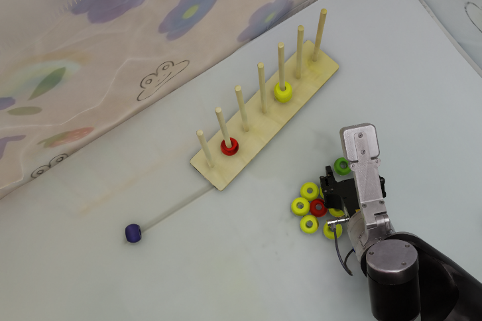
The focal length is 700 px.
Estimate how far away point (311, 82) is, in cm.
111.1
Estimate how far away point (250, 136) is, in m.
1.090
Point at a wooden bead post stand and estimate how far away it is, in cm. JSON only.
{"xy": [246, 129], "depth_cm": 107.8}
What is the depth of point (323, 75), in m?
1.113
